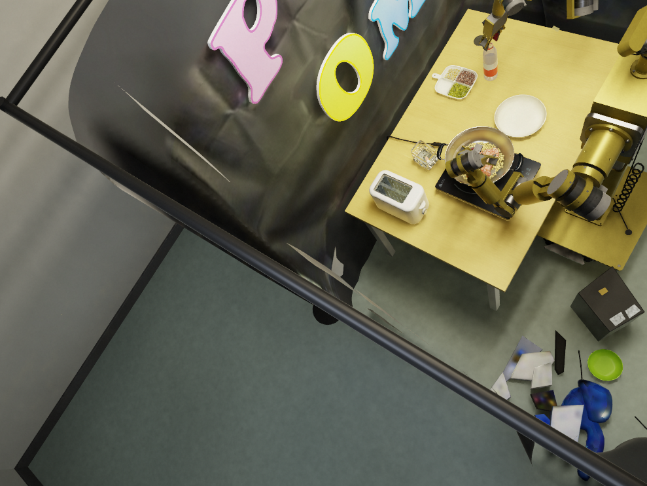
the white round plate at (517, 112) to the clear water bottle at (489, 69) straight line: 23 centimetres
the white divided dish at (446, 86) to the silver steel pan at (450, 152) straight line: 42 centimetres
the white toaster at (405, 194) to the silver wire utensil basket at (422, 164) straight line: 22 centimetres
the point at (605, 367) to the point at (624, 475) straight line: 222 centimetres
the point at (223, 145) to the point at (350, 268) straight line: 141 centimetres
the point at (103, 17) to the point at (169, 48) straight line: 20 centimetres
lens-to-point at (169, 48) distance: 125 centimetres
the white toaster at (405, 194) camera distance: 208 centimetres
